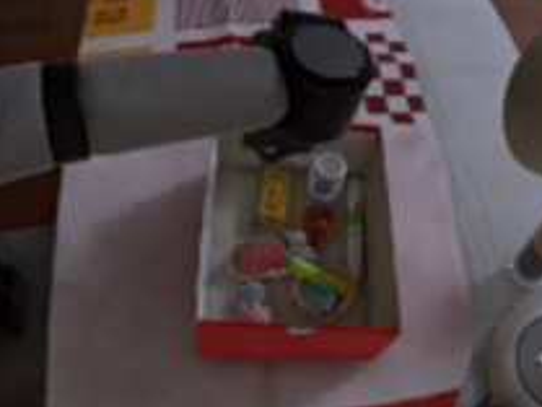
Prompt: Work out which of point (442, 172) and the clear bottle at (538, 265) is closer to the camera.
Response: The clear bottle at (538, 265).

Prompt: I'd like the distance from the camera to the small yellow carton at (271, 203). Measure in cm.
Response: Roughly 67.1cm.

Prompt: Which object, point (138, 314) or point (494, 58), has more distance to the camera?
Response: Point (494, 58).

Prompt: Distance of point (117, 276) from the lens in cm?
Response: Roughly 66.3cm.

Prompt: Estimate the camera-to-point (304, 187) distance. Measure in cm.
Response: Roughly 72.1cm.

